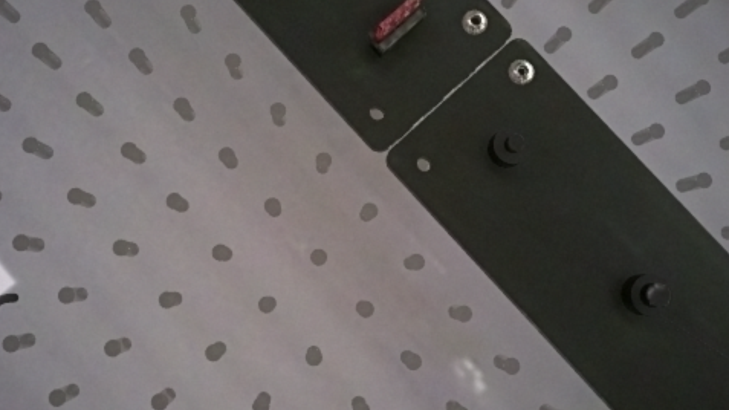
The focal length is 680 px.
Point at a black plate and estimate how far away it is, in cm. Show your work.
Location: (592, 207)
Opposite edges: (568, 364), (708, 231)
Apparent size = √((708 − 568)² + (364 − 231)²) = 193 px
True size ≈ 7.1 cm
Depth = focal length × true size ÷ apparent size = 680 × 7.1 ÷ 193 = 25.0 cm
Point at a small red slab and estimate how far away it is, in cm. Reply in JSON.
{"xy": [411, 5], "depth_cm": 23.4}
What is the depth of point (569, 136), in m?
0.249
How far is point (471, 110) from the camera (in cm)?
24.8
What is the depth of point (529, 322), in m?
0.246
